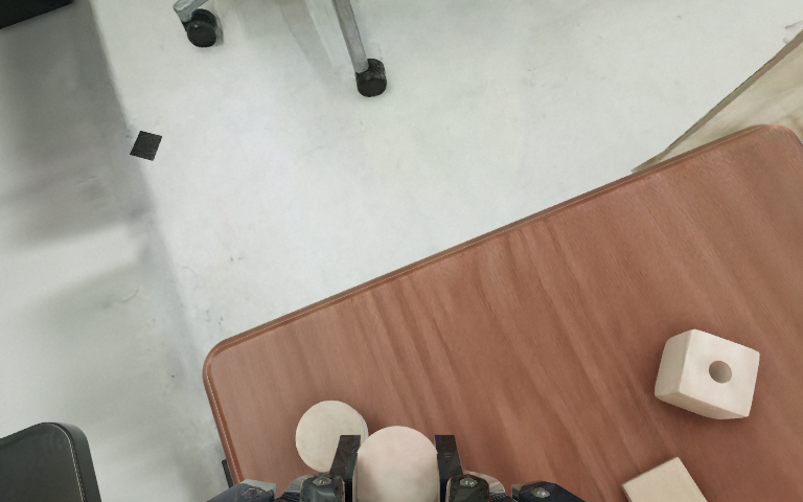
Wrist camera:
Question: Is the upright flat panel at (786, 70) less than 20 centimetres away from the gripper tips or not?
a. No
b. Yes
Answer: a. No

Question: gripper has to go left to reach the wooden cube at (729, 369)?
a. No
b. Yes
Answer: a. No

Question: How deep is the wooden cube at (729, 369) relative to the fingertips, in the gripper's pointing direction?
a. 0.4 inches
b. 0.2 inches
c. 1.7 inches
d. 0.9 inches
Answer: c. 1.7 inches

